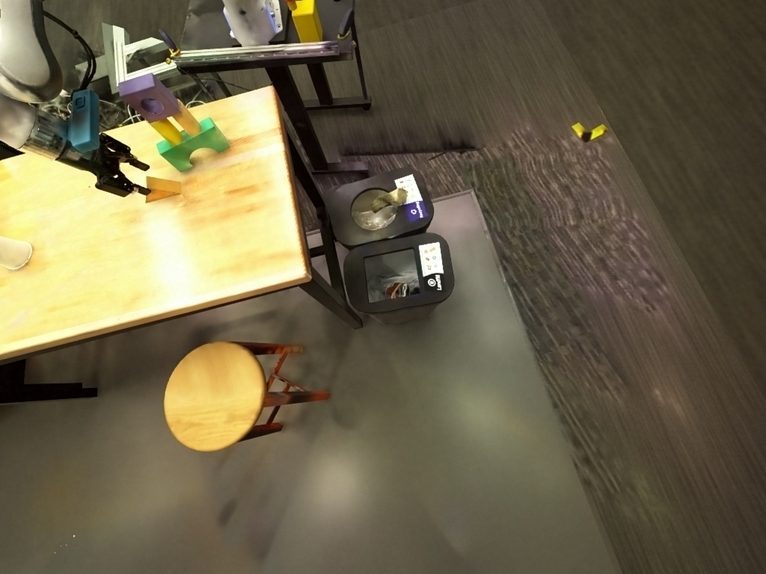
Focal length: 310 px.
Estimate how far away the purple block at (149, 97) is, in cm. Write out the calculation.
True size ≈ 8.1 cm
Opposite edges: (136, 111), (163, 84)
Apparent size = √((163 - 136)² + (111 - 84)²) = 38 px
Depth = focal length · true size / apparent size = 310 · 8.1 / 38 = 66.1 cm
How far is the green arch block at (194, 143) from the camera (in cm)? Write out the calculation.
True size ≈ 15.5 cm
Opposite edges: (165, 159), (220, 131)
Apparent size = √((220 - 165)² + (159 - 131)²) = 62 px
Depth = focal length · true size / apparent size = 310 · 15.5 / 62 = 77.5 cm
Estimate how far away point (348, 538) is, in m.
1.40
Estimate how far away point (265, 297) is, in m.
1.74
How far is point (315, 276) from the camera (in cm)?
85.1
